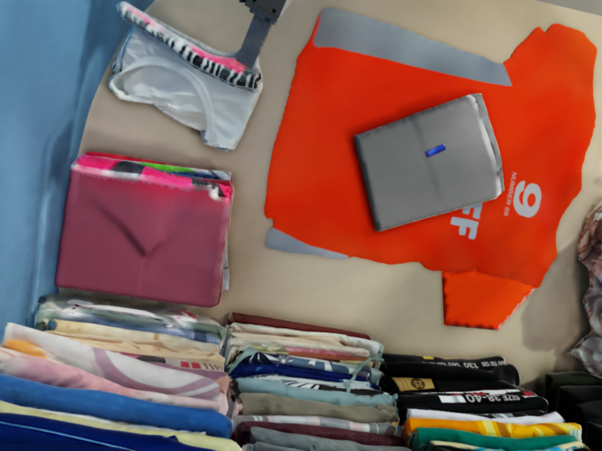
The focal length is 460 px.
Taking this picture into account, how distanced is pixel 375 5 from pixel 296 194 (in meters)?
0.358

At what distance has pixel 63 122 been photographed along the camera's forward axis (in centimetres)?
75.7

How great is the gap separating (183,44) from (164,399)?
476 mm

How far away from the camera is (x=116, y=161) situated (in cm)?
72.4

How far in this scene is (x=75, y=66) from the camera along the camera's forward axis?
769 millimetres

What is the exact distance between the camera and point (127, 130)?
31.16 inches

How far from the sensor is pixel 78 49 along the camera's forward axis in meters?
0.769

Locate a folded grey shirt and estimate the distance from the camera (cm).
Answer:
(406, 172), 83.4 cm

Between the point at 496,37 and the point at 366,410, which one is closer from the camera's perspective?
the point at 366,410

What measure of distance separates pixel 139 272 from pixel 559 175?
79.4 cm

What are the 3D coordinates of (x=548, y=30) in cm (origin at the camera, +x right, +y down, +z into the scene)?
(45.3, -35.7, 84.4)

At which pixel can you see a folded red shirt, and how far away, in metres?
[124, 203], 0.726 metres

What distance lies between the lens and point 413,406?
2.408 feet

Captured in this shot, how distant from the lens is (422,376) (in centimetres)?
82.5

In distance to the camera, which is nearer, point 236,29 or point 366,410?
point 366,410

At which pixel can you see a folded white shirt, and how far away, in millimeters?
[213, 88], 768 millimeters

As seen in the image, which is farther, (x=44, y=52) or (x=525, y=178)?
(x=525, y=178)

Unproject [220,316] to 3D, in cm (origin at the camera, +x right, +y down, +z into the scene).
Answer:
(-15.1, 17.0, 86.4)

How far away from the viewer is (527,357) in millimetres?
953

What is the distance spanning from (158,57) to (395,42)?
408mm
